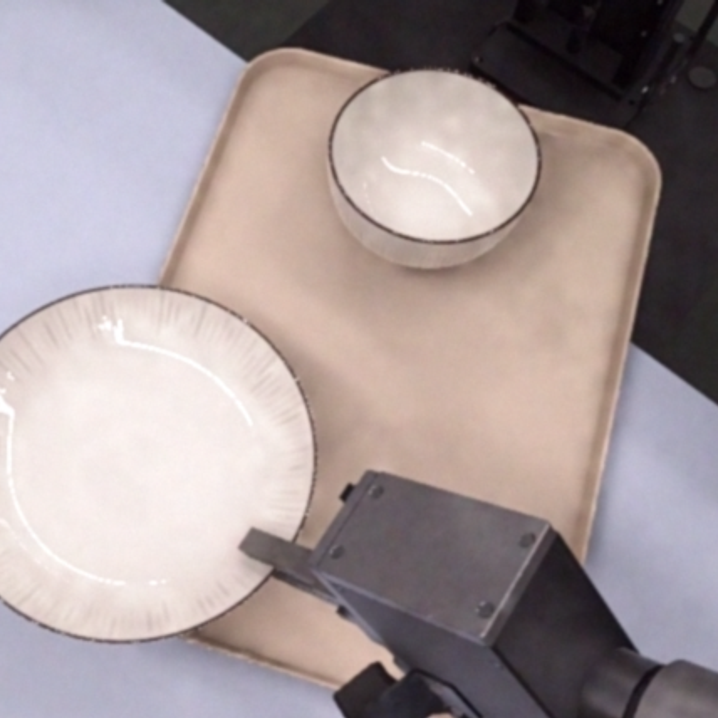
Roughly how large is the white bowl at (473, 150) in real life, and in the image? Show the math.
Physical size ≈ 11.7 cm
Edges: (328, 167), (541, 167)
Size in the image = 541 - 328 = 213 px
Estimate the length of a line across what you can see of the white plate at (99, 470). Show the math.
Physical size ≈ 17.9 cm
Edges: (127, 285), (127, 643)
Size in the image = 643 - 285 = 358 px
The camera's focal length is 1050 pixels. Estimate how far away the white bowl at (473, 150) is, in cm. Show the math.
Distance = focal length * physical size / size in the image = 1050 * 11.7 / 213 = 57.7 cm
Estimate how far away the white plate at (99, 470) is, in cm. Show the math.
Distance = focal length * physical size / size in the image = 1050 * 17.9 / 358 = 52.5 cm
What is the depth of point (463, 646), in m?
0.33
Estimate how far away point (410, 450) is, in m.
0.58
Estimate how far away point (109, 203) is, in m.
0.64
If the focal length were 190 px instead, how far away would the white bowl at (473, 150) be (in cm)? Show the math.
Distance = focal length * physical size / size in the image = 190 * 11.7 / 213 = 10.4 cm
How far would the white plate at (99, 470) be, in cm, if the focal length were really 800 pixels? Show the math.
Distance = focal length * physical size / size in the image = 800 * 17.9 / 358 = 40.0 cm
